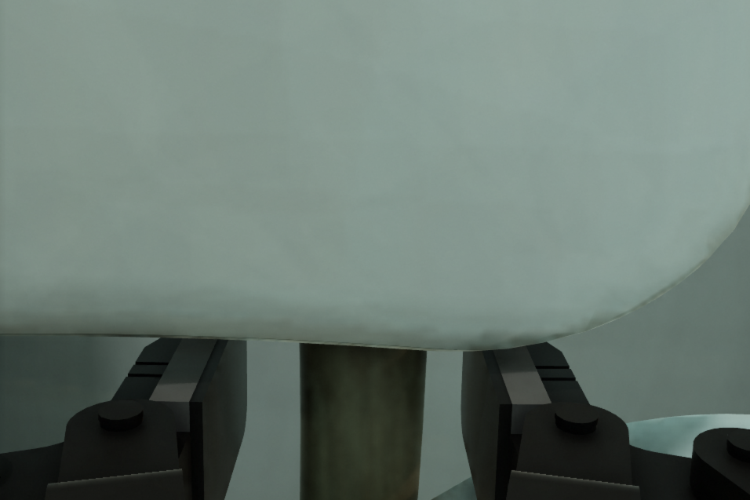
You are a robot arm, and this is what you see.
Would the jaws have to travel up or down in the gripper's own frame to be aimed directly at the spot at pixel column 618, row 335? down
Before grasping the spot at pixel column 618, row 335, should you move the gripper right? yes
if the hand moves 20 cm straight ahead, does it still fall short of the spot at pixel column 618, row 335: yes
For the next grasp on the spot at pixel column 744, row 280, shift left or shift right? right
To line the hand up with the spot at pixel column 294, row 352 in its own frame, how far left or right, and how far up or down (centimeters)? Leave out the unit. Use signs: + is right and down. [-4.1, 15.2]
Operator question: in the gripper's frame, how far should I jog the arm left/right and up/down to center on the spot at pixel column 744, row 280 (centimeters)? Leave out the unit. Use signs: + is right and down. [20.2, 10.3]
